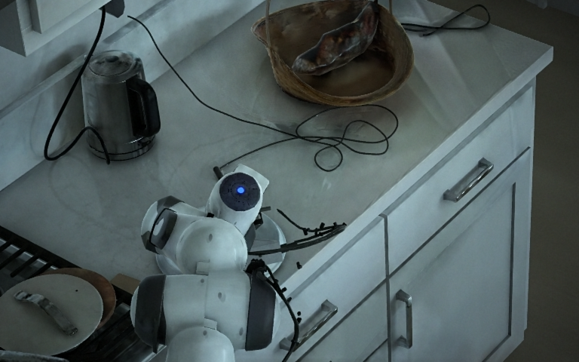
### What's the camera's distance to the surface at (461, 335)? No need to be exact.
13 feet

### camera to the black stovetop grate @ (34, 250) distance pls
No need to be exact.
11 feet

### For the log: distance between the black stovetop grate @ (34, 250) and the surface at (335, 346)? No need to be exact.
2 feet

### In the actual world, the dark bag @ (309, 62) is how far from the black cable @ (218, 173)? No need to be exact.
1 foot

